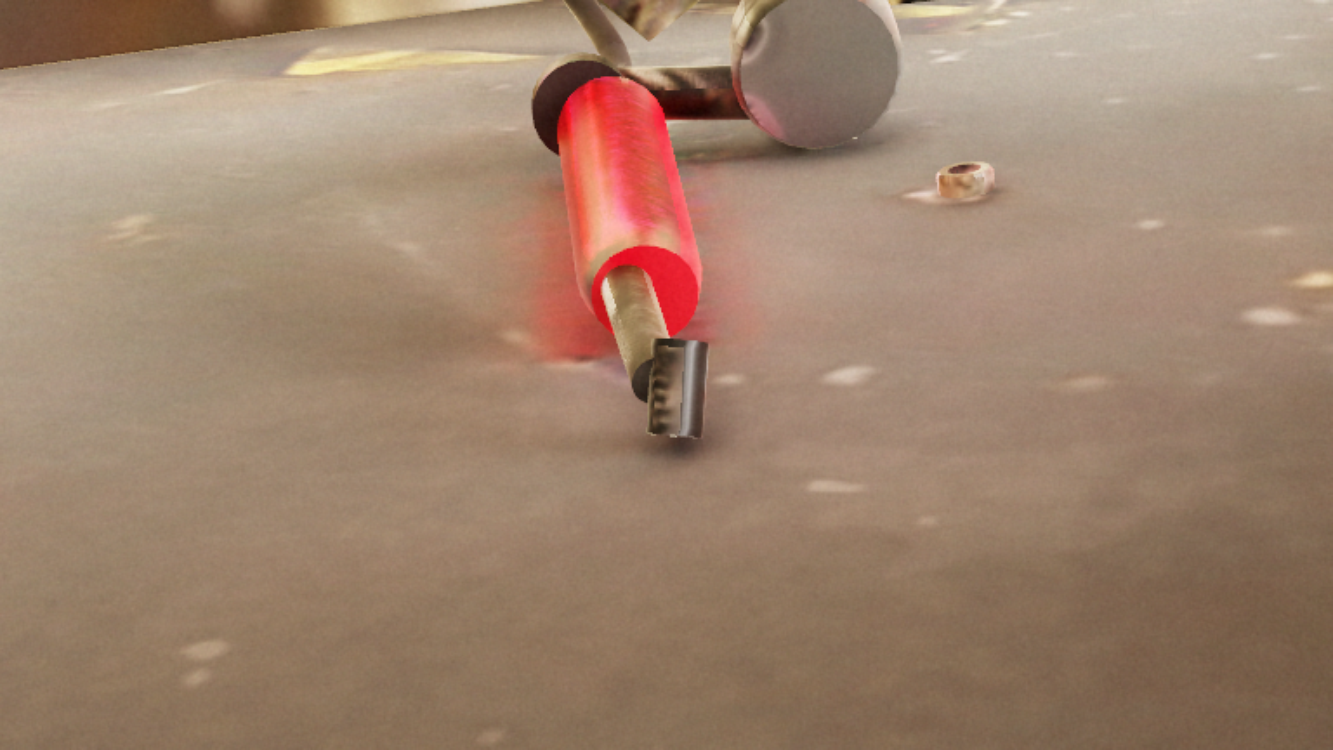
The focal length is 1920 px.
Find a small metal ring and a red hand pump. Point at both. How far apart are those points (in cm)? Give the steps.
Small metal ring: at (955, 186), depth ≈ 50.0 cm
Red hand pump: at (634, 210), depth ≈ 43.4 cm
Offset across the image ≈ 8.3 cm
Depth offset = 50.0 − 43.4 = 6.6 cm
Total distance = √(offset across the image² + depth offset²) = √(8.3² + 6.6²) = 10.6 cm
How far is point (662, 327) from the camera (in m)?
0.389
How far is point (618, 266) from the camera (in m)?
0.419
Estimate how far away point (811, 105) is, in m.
0.562
